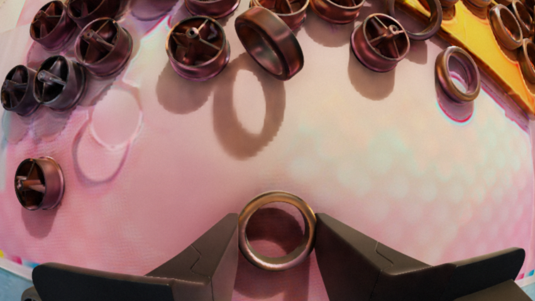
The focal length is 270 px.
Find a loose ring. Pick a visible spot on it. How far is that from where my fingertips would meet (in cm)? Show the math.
Where the fingertips would meet: pixel (270, 225), depth ~ 11.0 cm
Loose ring: pixel (247, 212), depth ~ 10.2 cm
Ahead = object depth - fingertip depth = 10.2 - 11.0 = -0.8 cm
Right of the fingertips ~ -1.0 cm
Down from the fingertips ~ -0.6 cm
Straight-line distance = sqrt(ahead**2 + right**2 + down**2) = sqrt((-0.8)**2 + (-1.0)**2 + (-0.6)**2) = 1.4 cm
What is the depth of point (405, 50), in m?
0.104
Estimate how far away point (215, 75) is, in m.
0.112
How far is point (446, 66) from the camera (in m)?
0.108
